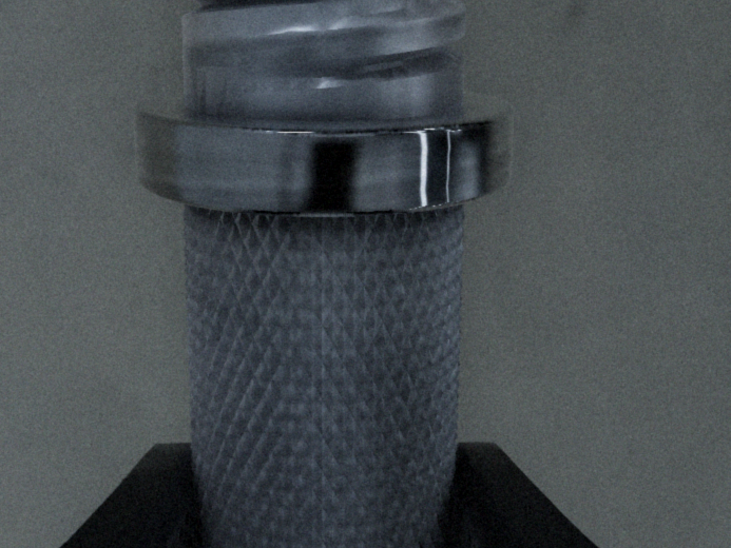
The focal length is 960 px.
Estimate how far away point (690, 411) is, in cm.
17.6
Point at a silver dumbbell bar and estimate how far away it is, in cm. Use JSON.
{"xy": [302, 332], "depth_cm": 7.6}
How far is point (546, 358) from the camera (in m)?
0.17
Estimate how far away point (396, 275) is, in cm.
7.7
